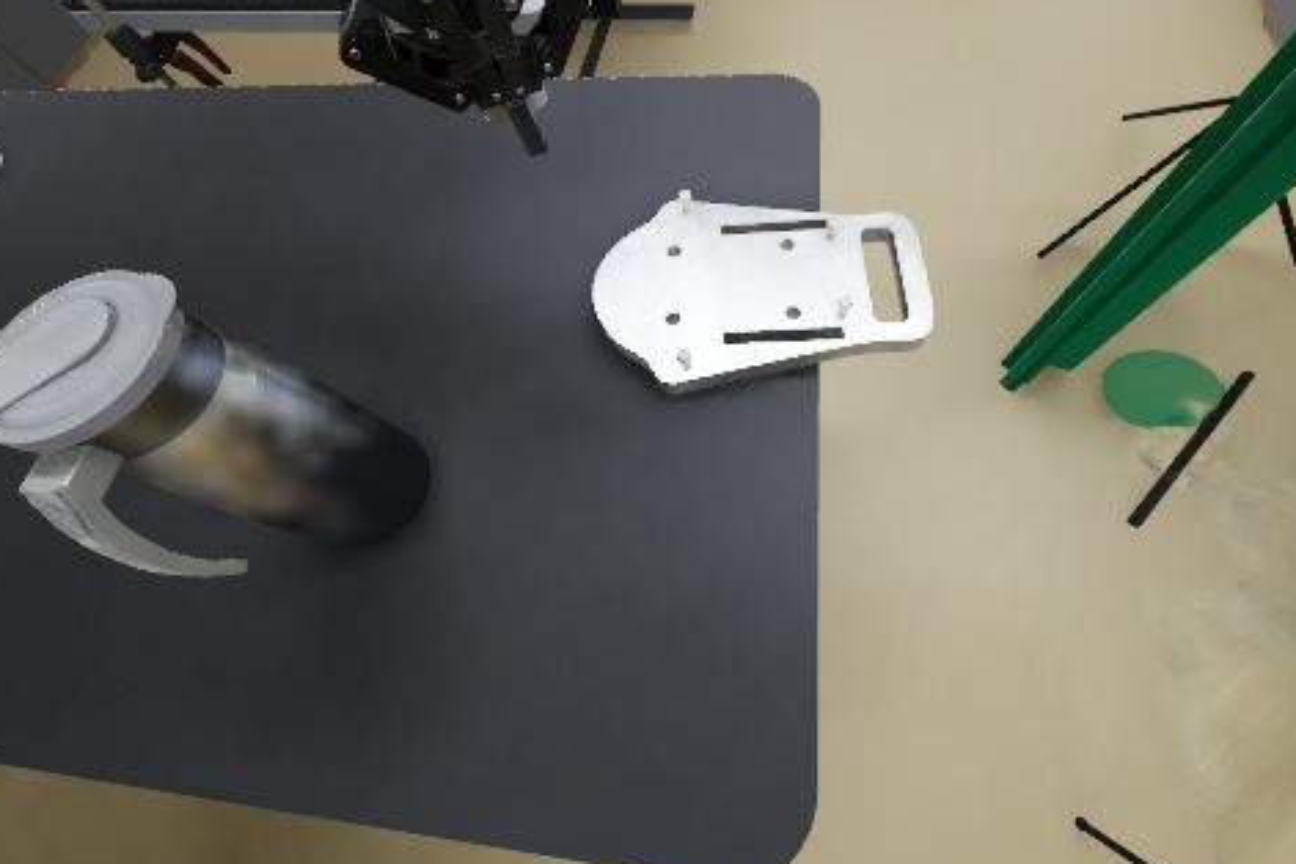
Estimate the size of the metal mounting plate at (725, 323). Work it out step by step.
True size ≈ 28.2 cm
Edges: (594, 307), (921, 248)
Size in pixels = sqrt((921 - 594)^2 + (307 - 248)^2) = 332 px
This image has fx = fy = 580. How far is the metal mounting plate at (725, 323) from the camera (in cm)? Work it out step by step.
Depth = focal length * true size / size in pixels = 580 * 28.2 / 332 = 49.3 cm
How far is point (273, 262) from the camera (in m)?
0.584
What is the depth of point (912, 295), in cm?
46.9
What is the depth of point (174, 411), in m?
0.268
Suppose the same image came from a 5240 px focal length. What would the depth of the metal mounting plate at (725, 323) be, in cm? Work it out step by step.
Depth = focal length * true size / size in pixels = 5240 * 28.2 / 332 = 445.1 cm
